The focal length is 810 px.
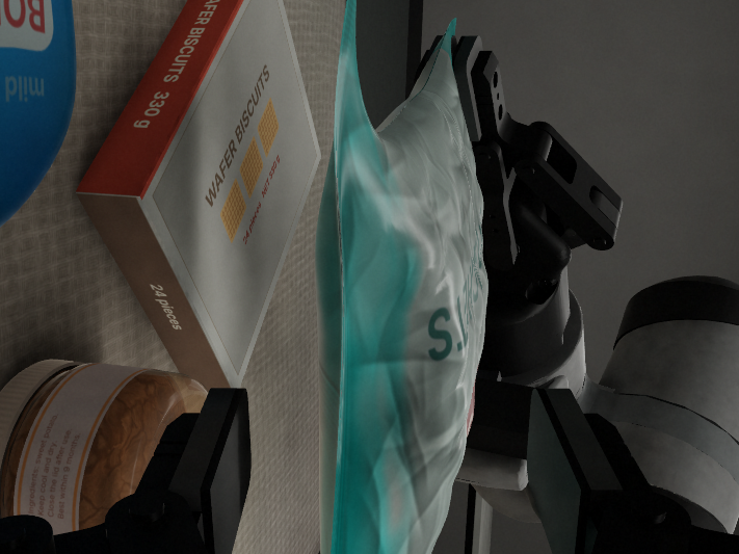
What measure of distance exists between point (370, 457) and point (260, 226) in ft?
1.093

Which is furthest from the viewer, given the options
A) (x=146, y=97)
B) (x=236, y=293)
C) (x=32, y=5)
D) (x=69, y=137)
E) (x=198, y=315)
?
(x=236, y=293)

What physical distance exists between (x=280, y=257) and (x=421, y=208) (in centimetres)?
36.6

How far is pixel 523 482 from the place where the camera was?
39.0 cm

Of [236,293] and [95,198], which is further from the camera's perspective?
[236,293]

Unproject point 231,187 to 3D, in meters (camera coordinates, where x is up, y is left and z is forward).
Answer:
(0.048, 0.074, 0.433)

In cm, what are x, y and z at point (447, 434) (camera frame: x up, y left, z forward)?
(-3.5, -1.7, 17.8)

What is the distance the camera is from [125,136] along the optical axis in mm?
365

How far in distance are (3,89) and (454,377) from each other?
137 mm

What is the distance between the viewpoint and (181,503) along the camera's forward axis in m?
0.121

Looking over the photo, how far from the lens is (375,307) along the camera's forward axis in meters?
0.150

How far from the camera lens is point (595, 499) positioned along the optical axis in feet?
0.416

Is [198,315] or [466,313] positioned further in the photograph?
[198,315]

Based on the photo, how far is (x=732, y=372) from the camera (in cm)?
45.2

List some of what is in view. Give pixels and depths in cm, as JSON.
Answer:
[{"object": "white flat box", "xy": [212, 268], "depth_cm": 41.8}]

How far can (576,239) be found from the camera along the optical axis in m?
0.363

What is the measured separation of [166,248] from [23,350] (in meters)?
0.077

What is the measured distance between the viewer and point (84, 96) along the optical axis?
0.347 meters
